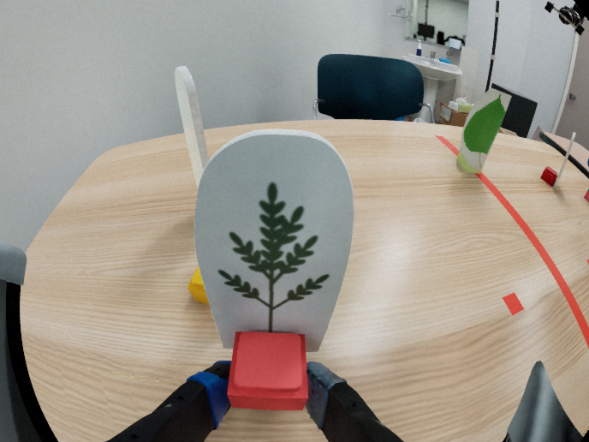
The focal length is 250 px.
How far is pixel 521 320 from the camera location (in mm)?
147

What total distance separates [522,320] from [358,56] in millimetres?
981

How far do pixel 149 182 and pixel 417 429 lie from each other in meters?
0.382

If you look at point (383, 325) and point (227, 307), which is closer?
point (227, 307)

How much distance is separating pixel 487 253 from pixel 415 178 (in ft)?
0.436

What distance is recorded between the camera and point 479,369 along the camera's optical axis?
12.6 centimetres

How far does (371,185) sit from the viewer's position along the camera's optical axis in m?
0.284

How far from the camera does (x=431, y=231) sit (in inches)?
8.98

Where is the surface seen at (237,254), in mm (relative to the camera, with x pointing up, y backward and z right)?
(-11, -80, -18)

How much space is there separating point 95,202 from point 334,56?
88.6cm

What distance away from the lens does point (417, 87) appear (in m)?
0.856

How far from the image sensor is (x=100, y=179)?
12.77 inches

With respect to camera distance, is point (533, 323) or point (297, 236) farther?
point (533, 323)

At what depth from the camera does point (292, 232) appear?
75mm

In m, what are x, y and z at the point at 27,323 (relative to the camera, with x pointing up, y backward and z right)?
(-0.103, -0.138, -0.268)

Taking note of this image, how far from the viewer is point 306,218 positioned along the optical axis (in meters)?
0.073

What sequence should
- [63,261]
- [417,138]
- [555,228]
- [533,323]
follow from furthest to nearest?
[417,138] → [555,228] → [63,261] → [533,323]
